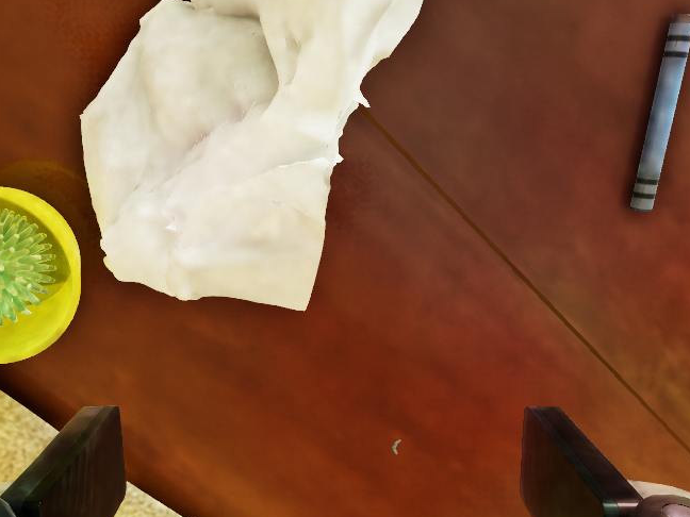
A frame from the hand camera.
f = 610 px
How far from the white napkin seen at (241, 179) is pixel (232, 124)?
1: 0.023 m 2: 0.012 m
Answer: 1
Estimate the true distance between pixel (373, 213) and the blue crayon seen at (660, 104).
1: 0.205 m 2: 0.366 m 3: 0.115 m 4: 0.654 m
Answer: 3
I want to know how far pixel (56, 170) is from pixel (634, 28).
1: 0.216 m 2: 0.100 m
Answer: 1
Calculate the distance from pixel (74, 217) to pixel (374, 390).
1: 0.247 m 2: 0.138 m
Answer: 2
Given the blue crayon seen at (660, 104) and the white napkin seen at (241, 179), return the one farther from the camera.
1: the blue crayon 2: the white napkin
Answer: 1
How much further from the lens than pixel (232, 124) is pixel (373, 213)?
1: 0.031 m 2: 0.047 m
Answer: 2
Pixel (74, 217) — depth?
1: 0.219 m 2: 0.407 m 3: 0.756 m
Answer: 1
